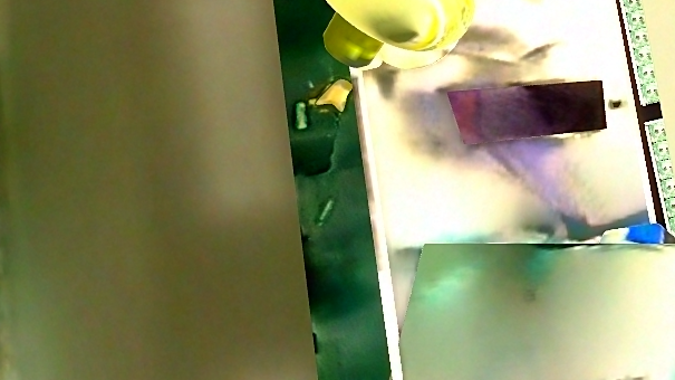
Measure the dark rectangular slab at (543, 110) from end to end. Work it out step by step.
Actual span ≈ 19.9 cm
Endpoints: (455, 118), (605, 106)
Apparent span = √((605 − 455)² + (118 − 106)²) = 150 px
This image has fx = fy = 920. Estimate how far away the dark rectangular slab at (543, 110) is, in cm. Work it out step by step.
Depth = focal length × actual span ÷ apparent span = 920 × 19.9 ÷ 150 = 122.1 cm
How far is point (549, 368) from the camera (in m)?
1.166
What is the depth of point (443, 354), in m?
1.219
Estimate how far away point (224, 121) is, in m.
2.745
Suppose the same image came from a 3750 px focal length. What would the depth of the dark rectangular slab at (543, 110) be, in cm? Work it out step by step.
Depth = focal length × actual span ÷ apparent span = 3750 × 19.9 ÷ 150 = 497.5 cm
